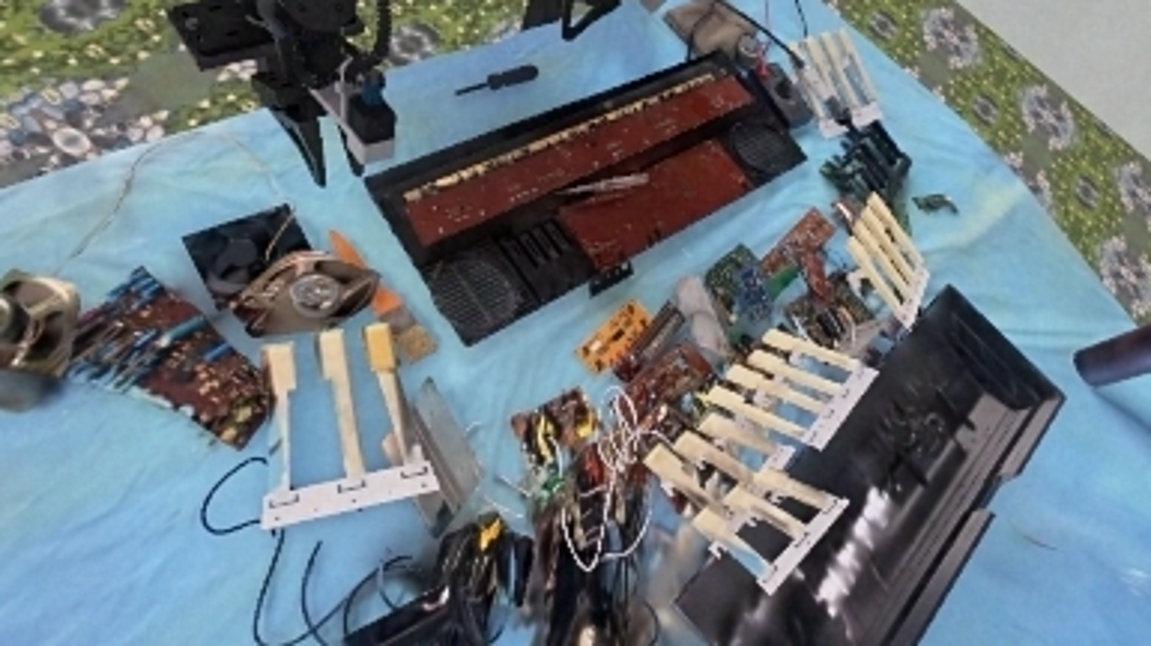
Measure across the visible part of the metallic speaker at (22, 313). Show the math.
Real size ≈ 9.1 cm
Opposite edges: (8, 370), (32, 275)
Size in pixels = √((32 - 8)² + (370 - 275)²) = 98 px
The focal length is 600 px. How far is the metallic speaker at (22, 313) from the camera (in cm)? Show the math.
Depth = focal length × real size / size in pixels = 600 × 9.1 / 98 = 55.7 cm
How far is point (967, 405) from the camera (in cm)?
87.6
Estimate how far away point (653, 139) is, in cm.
83.9
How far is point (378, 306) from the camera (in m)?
0.653
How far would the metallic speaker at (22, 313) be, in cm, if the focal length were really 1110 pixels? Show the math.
Depth = focal length × real size / size in pixels = 1110 × 9.1 / 98 = 103.1 cm
